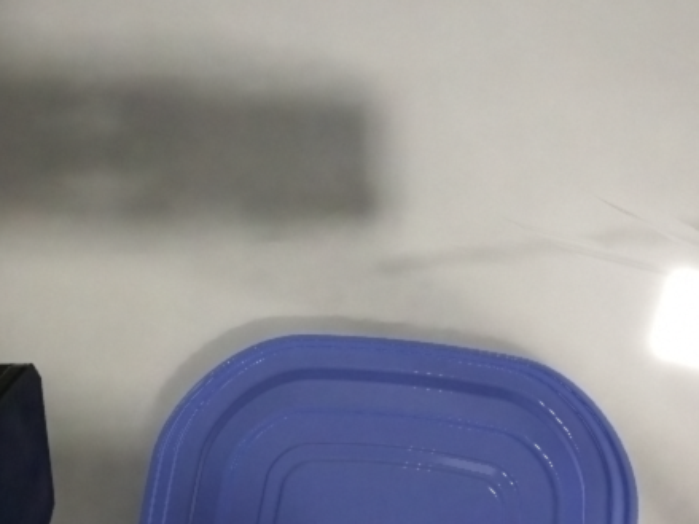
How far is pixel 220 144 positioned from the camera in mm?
180

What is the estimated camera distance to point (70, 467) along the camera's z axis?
0.19 m

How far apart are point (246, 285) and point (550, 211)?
0.07 m

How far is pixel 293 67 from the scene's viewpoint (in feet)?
0.58

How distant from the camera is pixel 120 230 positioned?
0.602ft

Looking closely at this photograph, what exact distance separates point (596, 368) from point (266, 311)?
8.1 centimetres

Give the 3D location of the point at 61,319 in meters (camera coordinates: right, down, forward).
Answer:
(-0.069, 0.014, 0.187)

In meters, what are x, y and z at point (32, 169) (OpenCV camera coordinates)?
(-0.075, -0.022, 0.181)

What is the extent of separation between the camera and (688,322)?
0.611ft

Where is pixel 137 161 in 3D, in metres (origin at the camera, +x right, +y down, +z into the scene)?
(-0.050, -0.024, 0.181)

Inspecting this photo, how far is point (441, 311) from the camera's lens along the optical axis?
0.611ft

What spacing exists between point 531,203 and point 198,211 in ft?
0.26

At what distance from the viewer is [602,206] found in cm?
18.2

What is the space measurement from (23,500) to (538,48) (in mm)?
142

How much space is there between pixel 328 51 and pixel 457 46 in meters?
0.03

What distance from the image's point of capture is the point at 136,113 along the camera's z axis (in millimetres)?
179

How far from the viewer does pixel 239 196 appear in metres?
0.18

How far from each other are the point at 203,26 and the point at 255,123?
2.5cm
